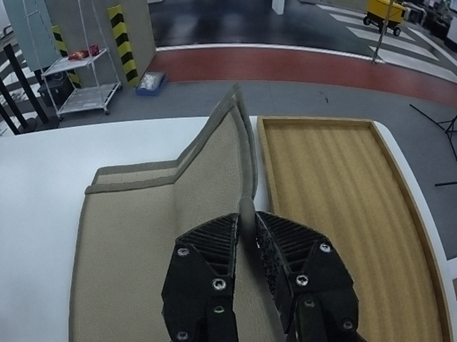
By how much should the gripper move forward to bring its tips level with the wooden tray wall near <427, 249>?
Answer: 0.086 m
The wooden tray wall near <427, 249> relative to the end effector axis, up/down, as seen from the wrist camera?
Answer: 0.127 m down
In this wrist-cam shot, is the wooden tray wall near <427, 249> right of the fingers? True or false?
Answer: true
